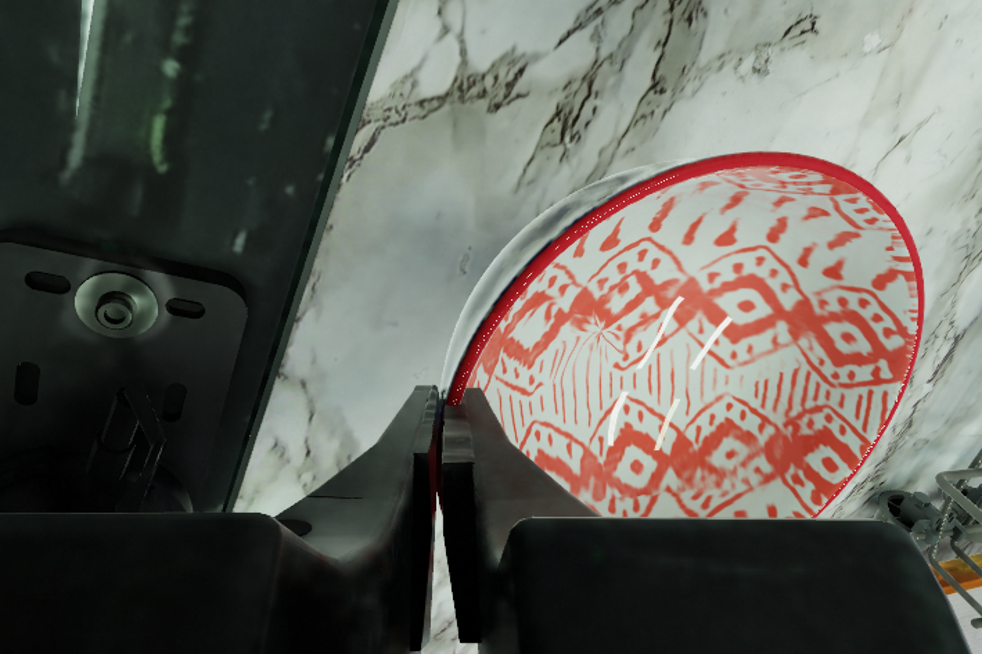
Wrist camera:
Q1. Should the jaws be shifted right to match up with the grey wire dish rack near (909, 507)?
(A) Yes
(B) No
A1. (A) Yes

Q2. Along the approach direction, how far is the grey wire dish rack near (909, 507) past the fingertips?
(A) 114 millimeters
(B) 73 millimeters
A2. (B) 73 millimeters

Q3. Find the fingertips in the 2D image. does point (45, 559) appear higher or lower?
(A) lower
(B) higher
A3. (A) lower

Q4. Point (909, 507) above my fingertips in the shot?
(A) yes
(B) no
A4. (B) no

